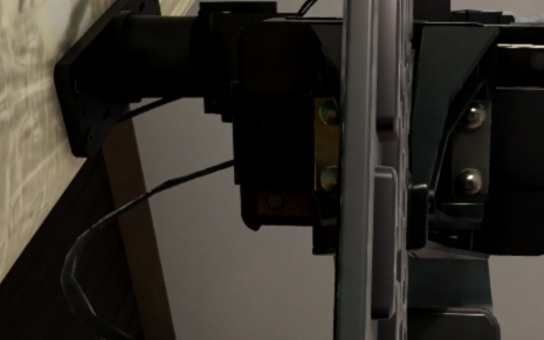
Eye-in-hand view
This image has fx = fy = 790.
Looking at this photo, what's the depth of the surface at (117, 36)? (Unit: inches)
~23.3 in

Now determine: the surface at (48, 241) or the surface at (434, 289), which is farther from the camera?
the surface at (48, 241)

Using depth, how far is the surface at (353, 221) from the surface at (48, 241)? (Unit: inches)
~64.0 in

I'd like the distance from the camera to the surface at (353, 221). (Unit: inches)
~2.7 in

At what distance from the camera does the surface at (29, 221) appear? (Unit: inches)
~19.8 in

Tell me how far into the scene the surface at (252, 125) sits, measured from the camera. (Unit: inches)
~9.3 in

What's the depth to the surface at (522, 217)? (Unit: inches)
~8.8 in

